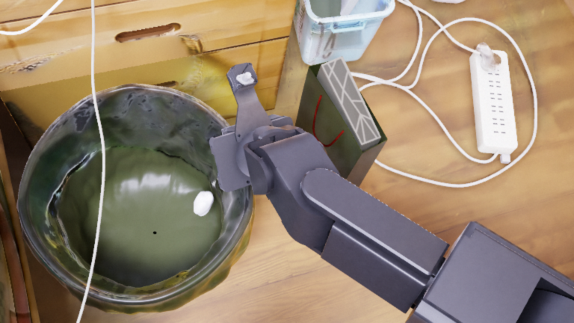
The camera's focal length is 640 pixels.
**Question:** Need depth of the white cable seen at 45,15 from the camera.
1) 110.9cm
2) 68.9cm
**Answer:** 2

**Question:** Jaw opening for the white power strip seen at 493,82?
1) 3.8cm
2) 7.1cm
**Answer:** 2

